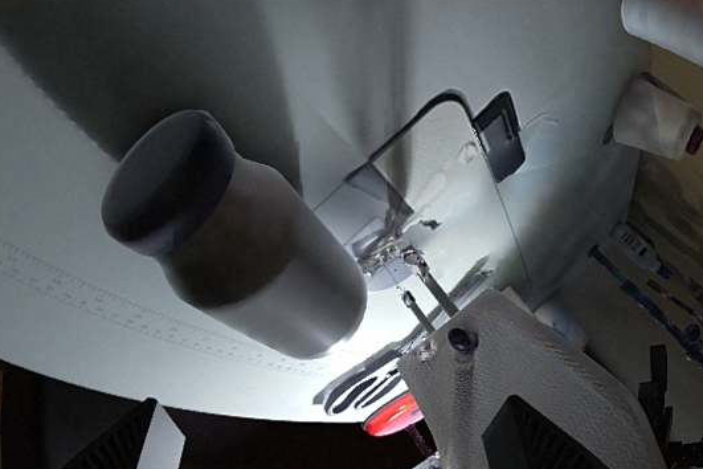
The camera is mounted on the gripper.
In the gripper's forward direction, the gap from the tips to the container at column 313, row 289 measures 2.9 cm.
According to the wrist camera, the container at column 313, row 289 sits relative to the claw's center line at 1.0 cm up.
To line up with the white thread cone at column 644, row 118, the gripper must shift right.
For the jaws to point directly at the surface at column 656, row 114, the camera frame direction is up.
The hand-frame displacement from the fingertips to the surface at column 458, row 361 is 5.6 cm to the right, 3.8 cm down and 2.8 cm forward.
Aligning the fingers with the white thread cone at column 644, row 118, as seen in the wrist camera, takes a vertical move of 2.5 cm up.
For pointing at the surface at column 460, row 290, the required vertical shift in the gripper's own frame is down.
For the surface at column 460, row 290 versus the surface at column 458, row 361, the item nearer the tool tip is the surface at column 458, row 361.
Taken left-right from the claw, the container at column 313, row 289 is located 0.7 cm to the left.
